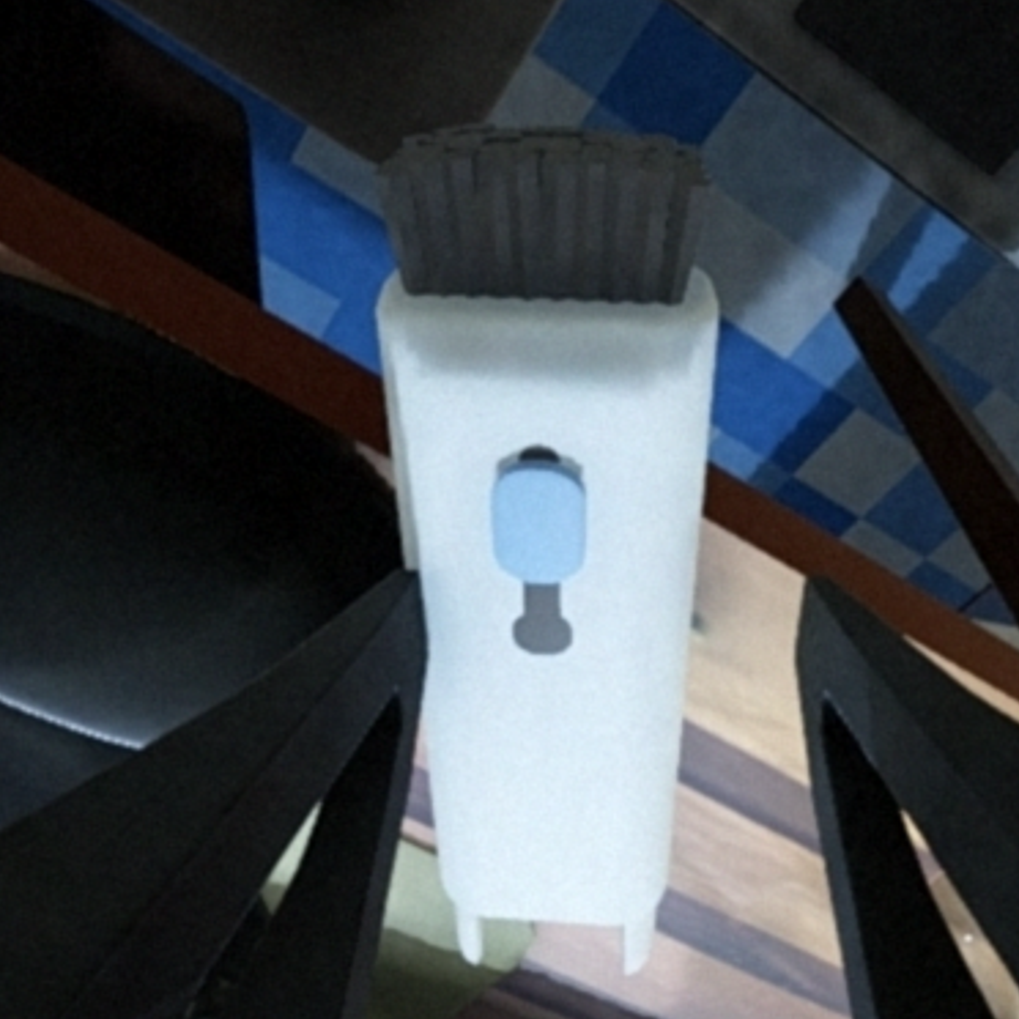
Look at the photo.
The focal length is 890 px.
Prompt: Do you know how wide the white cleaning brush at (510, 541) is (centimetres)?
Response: 3.7 cm

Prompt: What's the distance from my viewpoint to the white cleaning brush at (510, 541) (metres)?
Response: 0.102 m

